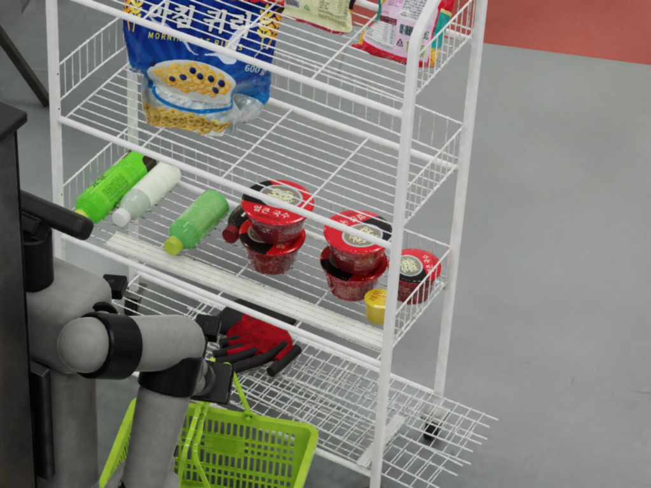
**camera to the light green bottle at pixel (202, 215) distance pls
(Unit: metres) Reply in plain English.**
The camera is 4.04 metres from the light green bottle at pixel (202, 215).

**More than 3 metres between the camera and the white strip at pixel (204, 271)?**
yes

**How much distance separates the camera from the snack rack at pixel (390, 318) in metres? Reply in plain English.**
The depth is 3.75 metres.

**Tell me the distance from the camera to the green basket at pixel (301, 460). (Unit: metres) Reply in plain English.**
It's roughly 4.01 metres from the lens.

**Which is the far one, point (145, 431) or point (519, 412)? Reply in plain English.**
Probably point (519, 412).

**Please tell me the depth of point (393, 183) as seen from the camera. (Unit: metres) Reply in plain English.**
It's about 4.85 metres away.

